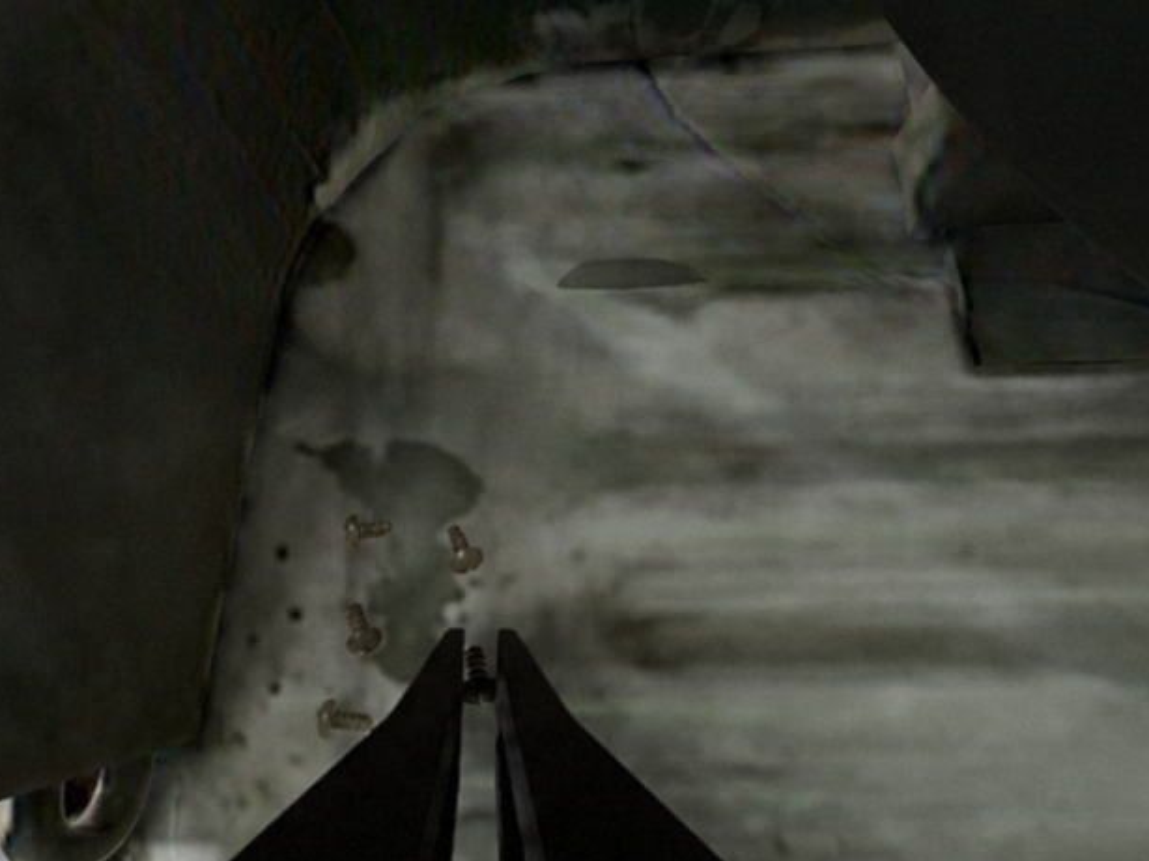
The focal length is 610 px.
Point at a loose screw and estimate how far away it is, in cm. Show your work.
Pixel: (481, 688)
Edge pixels: (480, 646), (480, 705)
Size in pixels = 705 - 646 = 59 px
Physical size ≈ 1.0 cm
Distance from the camera = focal length × physical size / size in pixels = 610 × 1.0 / 59 = 10.3 cm
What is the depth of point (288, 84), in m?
0.140
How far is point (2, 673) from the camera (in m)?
0.081
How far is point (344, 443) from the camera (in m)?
0.149
